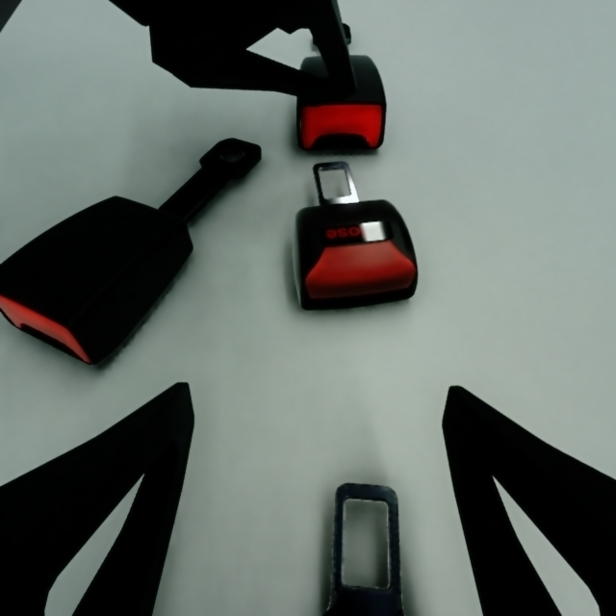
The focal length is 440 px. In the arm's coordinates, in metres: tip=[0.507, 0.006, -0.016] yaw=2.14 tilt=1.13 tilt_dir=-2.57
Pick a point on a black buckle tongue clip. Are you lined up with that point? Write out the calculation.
Black buckle tongue clip: at (342, 248)
Going straight down, the gripper lands at: (318, 459)
Offset right in the image ≈ 0.010 m
Offset up in the image ≈ 0.075 m
Image right, in the arm's axes = (cos(yaw), sin(yaw)) = (cos(2.14), sin(2.14)) = (-0.539, 0.842)
Image up, in the arm's axes = (-sin(yaw), cos(yaw)) = (-0.842, -0.539)
Move = offset right * image right + offset up * image up = 0.010 * (-0.539, 0.842) + 0.075 * (-0.842, -0.539) = (-0.069, -0.032) m
Goal = tip + move = (0.507, 0.006) + (-0.069, -0.032) = (0.438, -0.026) m
Distance to move = sqrt((-0.069)^2 + (-0.032)^2) = 0.076 m
Lined up (within 0.02 m)? 0.076 >= 0.02, so no
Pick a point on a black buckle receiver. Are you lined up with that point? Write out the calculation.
Black buckle receiver: at (94, 263)
Going straight down, the gripper lands at: (318, 459)
Offset right in the image ≈ -0.087 m
Offset up in the image ≈ 0.066 m
Image right, in the arm's axes = (cos(yaw), sin(yaw)) = (cos(2.14), sin(2.14)) = (-0.539, 0.842)
Image up, in the arm's axes = (-sin(yaw), cos(yaw)) = (-0.842, -0.539)
Move = offset right * image right + offset up * image up = -0.087 * (-0.539, 0.842) + 0.066 * (-0.842, -0.539) = (-0.009, -0.109) m
Goal = tip + move = (0.507, 0.006) + (-0.009, -0.109) = (0.498, -0.103) m
Distance to move = sqrt((-0.009)^2 + (-0.109)^2) = 0.109 m
Lined up (within 0.02 m)? 0.109 >= 0.02, so no
